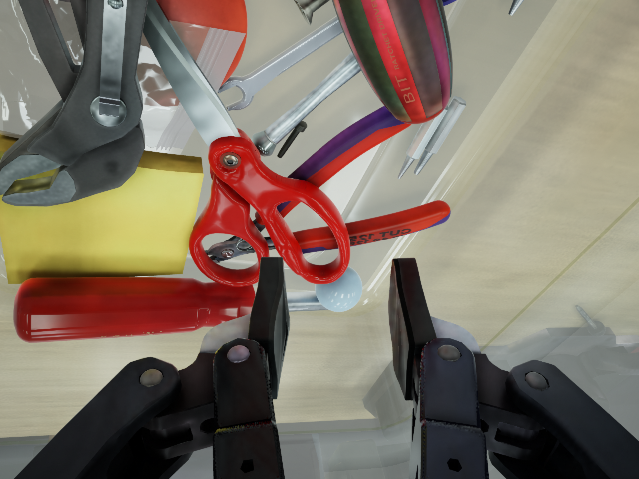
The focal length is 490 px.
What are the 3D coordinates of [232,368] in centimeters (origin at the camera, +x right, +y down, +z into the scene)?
(-1.9, 2.9, 10.8)

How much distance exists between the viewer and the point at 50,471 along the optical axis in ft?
0.288

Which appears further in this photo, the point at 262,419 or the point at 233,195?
the point at 233,195

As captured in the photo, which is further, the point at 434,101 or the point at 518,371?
the point at 434,101

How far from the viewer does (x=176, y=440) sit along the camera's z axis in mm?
112

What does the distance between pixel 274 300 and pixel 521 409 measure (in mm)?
65

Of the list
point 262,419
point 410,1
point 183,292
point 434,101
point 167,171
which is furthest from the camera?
point 183,292

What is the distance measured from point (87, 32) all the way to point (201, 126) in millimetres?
50

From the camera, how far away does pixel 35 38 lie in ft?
0.462

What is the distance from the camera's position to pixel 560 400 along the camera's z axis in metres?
0.101

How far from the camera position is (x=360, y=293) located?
0.871ft

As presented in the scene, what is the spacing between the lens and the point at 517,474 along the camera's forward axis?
0.367 ft

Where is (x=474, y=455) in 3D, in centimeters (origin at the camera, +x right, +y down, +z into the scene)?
(2.7, 3.8, 8.6)

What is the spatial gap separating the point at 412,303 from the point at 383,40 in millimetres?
80

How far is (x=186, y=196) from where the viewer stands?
0.673ft

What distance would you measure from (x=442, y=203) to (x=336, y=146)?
7.2 centimetres

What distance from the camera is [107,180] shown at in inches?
6.90
